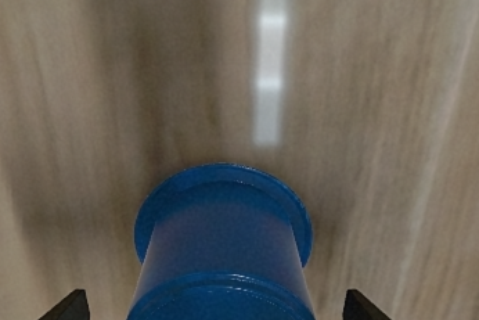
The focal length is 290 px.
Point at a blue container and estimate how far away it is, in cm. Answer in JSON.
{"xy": [209, 247], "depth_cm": 8.6}
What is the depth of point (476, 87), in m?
0.11
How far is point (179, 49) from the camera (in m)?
0.10
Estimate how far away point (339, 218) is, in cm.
12.7
